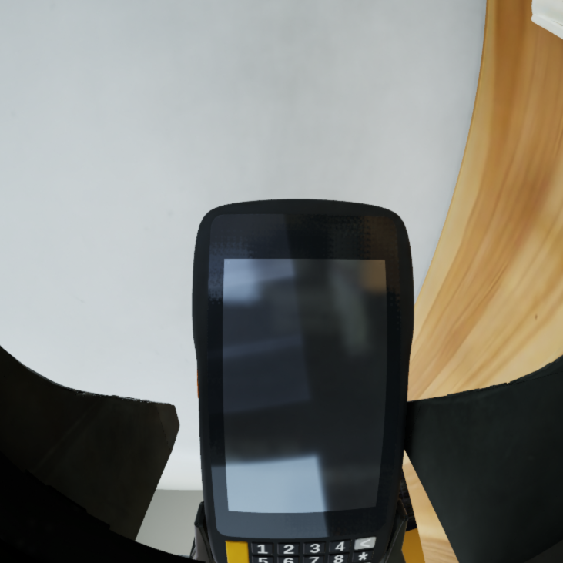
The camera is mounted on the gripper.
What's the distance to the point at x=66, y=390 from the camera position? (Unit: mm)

46 mm

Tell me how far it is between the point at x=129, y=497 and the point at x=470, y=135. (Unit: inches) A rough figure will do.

14 in

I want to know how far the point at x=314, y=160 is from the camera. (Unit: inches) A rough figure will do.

10 in

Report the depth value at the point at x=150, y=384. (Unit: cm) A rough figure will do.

55 cm

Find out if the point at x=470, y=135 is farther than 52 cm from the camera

no

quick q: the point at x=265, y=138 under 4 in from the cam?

no

